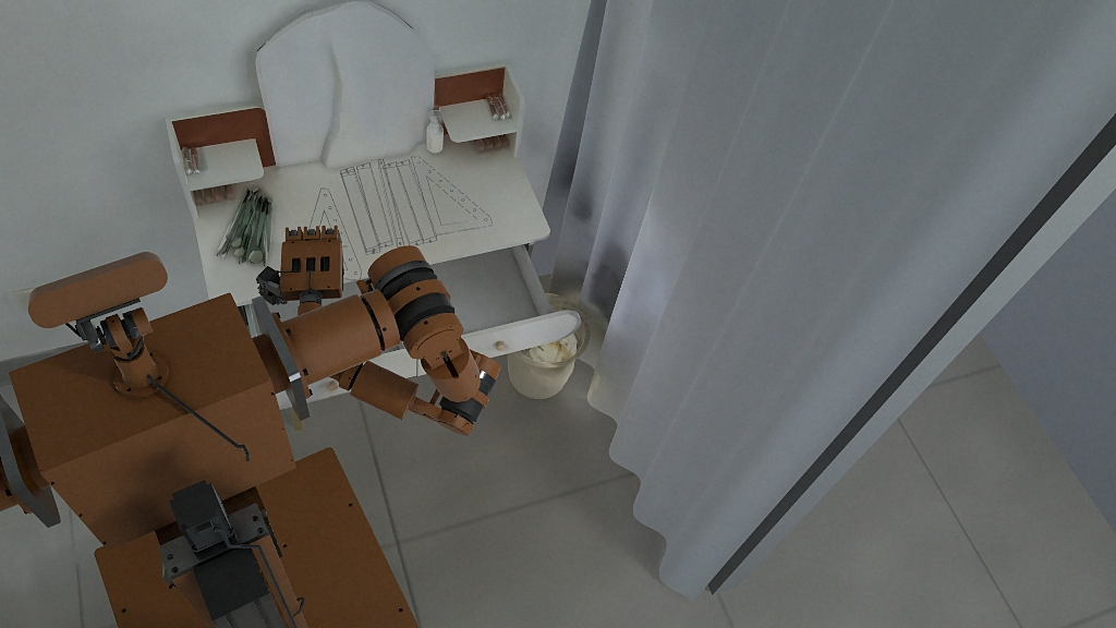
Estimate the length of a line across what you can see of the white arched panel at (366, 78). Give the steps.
Real size ≈ 39.6 cm
Endpoints: (262, 100), (433, 64)
Size in pixels = sqrt((433 - 262)^2 + (100 - 64)^2) = 175 px
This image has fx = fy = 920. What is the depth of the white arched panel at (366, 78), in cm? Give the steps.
Distance from the camera = focal length * real size / size in pixels = 920 * 39.6 / 175 = 208.2 cm
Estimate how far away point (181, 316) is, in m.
1.280
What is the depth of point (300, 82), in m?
2.055
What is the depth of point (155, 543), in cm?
213.6
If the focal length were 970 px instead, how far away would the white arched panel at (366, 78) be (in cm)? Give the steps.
Distance from the camera = focal length * real size / size in pixels = 970 * 39.6 / 175 = 219.5 cm
